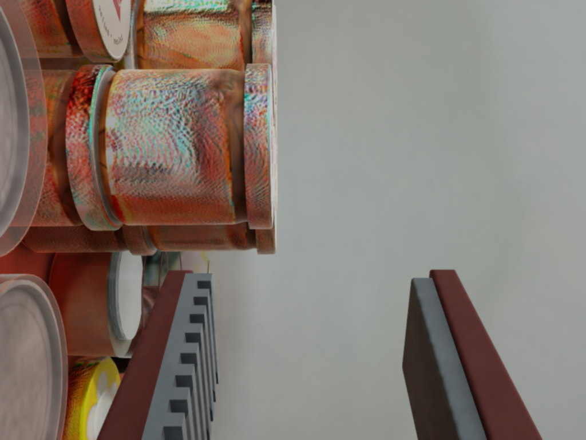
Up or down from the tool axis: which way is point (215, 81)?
down

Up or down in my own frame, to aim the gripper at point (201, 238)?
down

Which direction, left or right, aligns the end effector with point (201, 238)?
left

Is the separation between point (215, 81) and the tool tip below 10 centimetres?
no

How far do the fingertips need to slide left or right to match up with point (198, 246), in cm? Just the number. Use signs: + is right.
-6.5

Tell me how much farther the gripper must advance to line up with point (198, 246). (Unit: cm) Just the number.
27.9

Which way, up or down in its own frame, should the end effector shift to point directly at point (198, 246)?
down

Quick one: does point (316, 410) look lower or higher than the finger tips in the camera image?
lower

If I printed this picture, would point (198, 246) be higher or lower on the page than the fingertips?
higher

